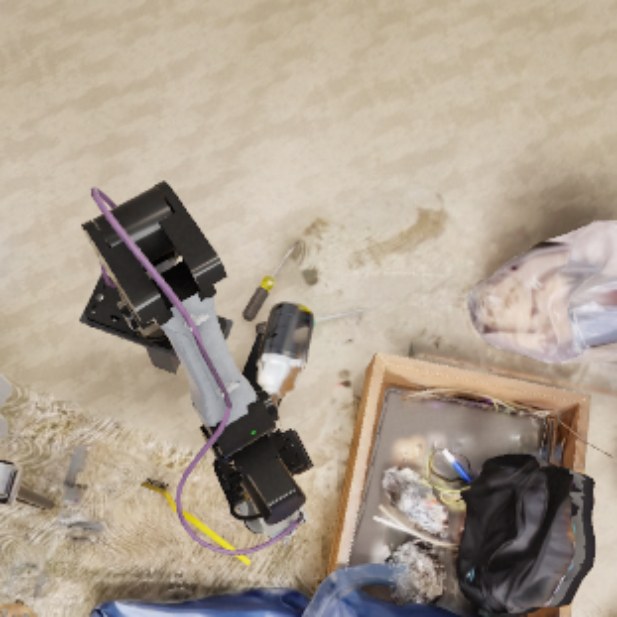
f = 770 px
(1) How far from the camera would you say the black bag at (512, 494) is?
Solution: 112.5 centimetres
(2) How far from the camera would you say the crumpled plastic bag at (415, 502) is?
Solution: 116.7 centimetres
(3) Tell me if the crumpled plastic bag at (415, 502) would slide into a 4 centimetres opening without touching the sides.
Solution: nope
